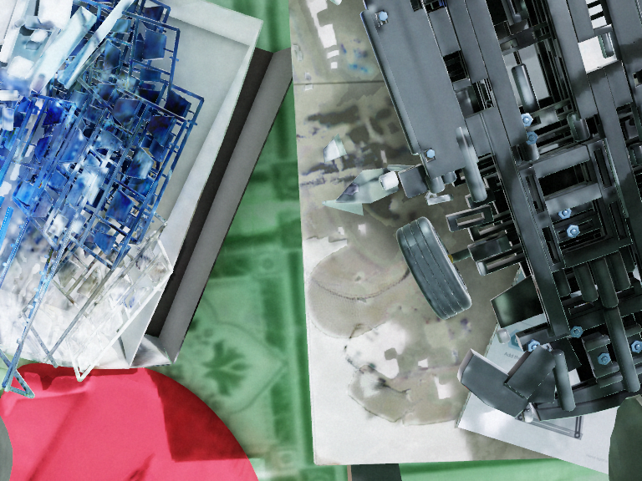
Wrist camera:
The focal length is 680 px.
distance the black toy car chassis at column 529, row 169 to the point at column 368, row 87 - 11.3 cm
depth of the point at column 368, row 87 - 38.2 cm
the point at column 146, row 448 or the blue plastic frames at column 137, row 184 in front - The blue plastic frames at column 137, row 184
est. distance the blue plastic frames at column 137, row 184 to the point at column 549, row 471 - 48.9 cm
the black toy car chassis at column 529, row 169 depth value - 31.0 cm
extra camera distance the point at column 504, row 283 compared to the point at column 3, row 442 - 30.0 cm
